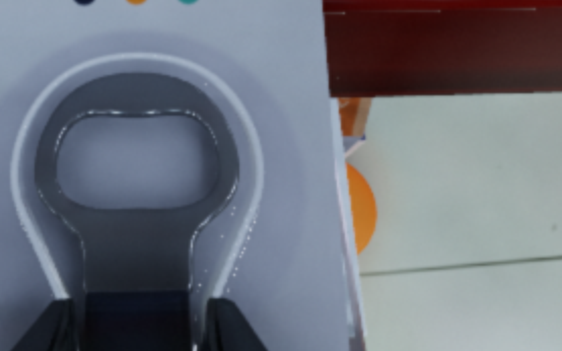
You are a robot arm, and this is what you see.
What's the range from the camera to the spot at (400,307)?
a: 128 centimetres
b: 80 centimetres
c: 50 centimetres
a: 128 centimetres
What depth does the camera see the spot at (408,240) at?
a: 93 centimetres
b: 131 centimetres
b: 131 centimetres
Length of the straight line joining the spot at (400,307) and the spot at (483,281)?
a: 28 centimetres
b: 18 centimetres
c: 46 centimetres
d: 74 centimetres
b: 18 centimetres
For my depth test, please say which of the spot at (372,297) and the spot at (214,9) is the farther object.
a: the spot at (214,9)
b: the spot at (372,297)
b: the spot at (372,297)
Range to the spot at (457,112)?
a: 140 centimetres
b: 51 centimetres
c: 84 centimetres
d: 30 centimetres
a: 140 centimetres
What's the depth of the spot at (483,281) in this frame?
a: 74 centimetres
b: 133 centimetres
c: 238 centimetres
b: 133 centimetres
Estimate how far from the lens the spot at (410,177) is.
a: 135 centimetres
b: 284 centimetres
a: 135 centimetres
